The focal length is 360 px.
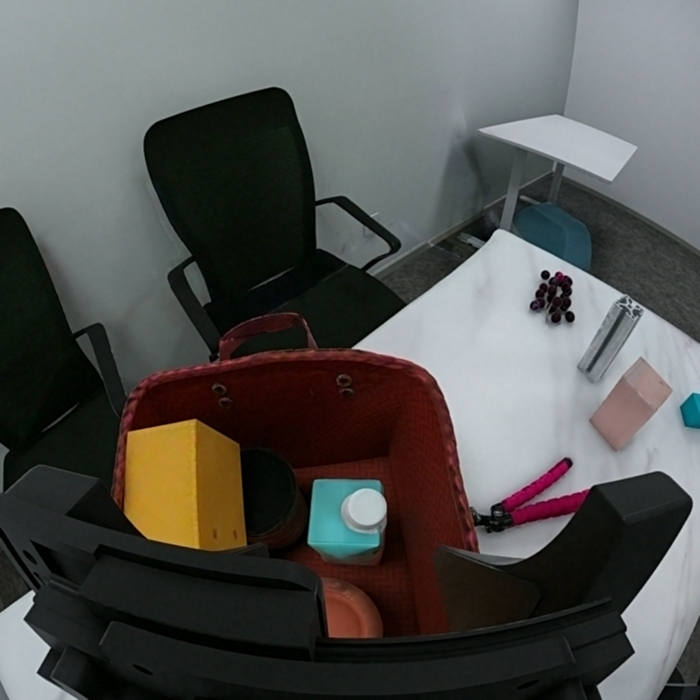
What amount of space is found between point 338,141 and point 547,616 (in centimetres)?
133.0

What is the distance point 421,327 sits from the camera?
0.541 metres

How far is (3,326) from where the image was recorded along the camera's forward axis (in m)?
0.561

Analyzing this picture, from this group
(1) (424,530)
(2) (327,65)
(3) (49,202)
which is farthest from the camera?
(2) (327,65)

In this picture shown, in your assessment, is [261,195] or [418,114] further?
[418,114]

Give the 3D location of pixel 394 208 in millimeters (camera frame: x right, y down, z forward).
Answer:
(204, -647, 1548)

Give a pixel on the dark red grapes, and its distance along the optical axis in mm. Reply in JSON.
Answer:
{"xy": [562, 305], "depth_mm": 529}

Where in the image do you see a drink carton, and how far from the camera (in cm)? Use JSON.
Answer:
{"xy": [347, 541], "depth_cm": 22.9}

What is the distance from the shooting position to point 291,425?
0.340m

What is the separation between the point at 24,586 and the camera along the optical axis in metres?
0.753

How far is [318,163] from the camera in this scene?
1124mm

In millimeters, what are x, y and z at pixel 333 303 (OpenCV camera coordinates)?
(-46, -133, 1016)

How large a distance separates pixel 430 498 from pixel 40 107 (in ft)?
3.296

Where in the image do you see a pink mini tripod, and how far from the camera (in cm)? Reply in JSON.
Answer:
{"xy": [495, 520], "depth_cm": 32.0}

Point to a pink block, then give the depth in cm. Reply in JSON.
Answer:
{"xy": [614, 423], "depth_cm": 37.0}

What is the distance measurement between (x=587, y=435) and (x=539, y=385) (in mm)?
101

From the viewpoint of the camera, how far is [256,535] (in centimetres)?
27.4

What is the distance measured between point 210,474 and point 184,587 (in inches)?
8.95

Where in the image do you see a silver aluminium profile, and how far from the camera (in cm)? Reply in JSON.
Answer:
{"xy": [608, 335], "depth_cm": 41.1}

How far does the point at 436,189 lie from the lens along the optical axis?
1686 mm

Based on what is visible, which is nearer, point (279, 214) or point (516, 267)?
point (516, 267)

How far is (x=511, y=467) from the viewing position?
384 millimetres
